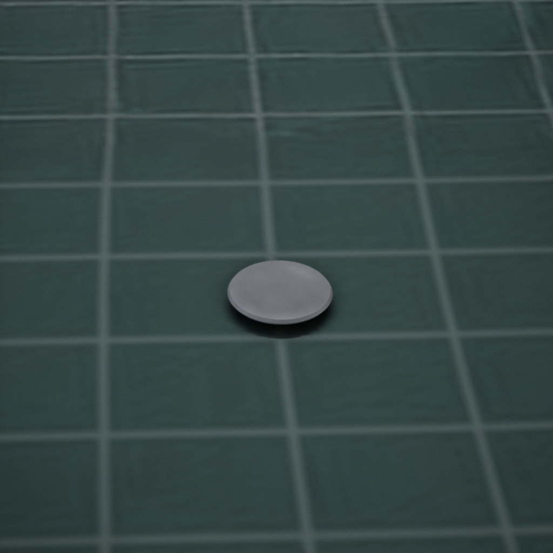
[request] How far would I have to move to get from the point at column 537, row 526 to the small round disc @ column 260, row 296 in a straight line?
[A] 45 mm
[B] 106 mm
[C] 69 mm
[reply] B
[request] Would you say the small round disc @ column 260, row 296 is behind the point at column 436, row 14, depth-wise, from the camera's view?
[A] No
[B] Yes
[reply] A
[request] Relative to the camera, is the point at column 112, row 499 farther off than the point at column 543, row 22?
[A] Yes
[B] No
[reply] B
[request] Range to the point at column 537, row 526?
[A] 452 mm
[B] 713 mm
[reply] A
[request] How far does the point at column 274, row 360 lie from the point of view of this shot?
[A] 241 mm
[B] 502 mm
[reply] B
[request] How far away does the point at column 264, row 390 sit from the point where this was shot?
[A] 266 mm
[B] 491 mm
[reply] B
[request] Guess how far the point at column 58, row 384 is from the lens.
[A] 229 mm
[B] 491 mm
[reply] B
